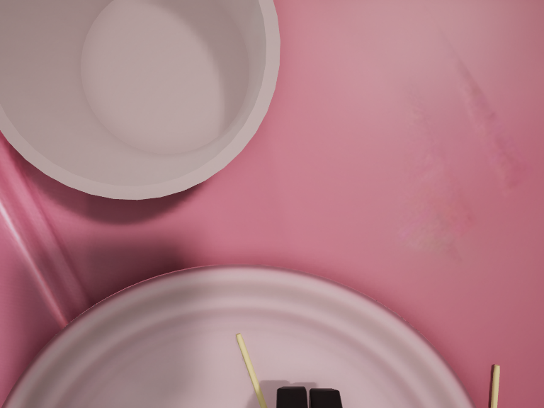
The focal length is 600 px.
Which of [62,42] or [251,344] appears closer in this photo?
[62,42]

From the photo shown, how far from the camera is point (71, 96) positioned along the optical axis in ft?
0.542

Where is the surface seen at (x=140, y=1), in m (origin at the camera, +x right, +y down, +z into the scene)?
(-0.037, -0.058, 0.172)

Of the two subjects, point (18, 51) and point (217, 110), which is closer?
point (18, 51)

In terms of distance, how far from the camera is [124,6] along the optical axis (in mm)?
172

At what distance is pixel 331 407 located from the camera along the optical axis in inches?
6.26

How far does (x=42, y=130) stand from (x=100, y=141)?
2.4 centimetres

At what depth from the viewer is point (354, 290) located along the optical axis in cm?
17.4

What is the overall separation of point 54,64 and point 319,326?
104 millimetres

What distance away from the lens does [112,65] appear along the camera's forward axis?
17.4cm

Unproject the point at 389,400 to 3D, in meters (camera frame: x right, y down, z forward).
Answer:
(0.036, 0.060, 0.185)

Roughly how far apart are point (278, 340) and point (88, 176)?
8.0cm

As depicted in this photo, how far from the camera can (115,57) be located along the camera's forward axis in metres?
0.173

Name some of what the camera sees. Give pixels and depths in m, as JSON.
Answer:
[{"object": "toothpick", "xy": [263, 404], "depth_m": 0.182}]

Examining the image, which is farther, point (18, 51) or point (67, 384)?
point (67, 384)

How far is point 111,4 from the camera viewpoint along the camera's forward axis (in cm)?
17.2

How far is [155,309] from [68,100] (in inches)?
2.49

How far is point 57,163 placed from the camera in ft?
0.435
